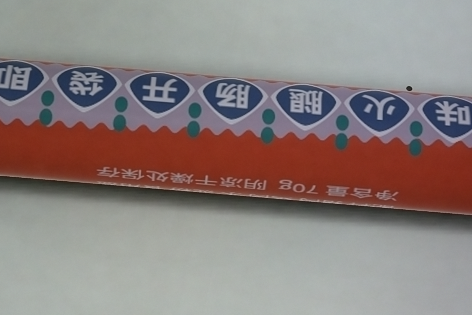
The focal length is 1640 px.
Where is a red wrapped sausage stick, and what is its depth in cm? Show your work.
Pixel: (168, 118)
Edge pixels: (169, 189), (178, 72)
Apparent size = √((178 − 169)² + (189 − 72)²) = 117 px
Real size ≈ 2.7 cm
Depth = focal length × real size ÷ apparent size = 1640 × 2.7 ÷ 117 = 37.8 cm
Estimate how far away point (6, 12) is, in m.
0.428
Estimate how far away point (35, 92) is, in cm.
37.9
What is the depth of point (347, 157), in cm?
37.6
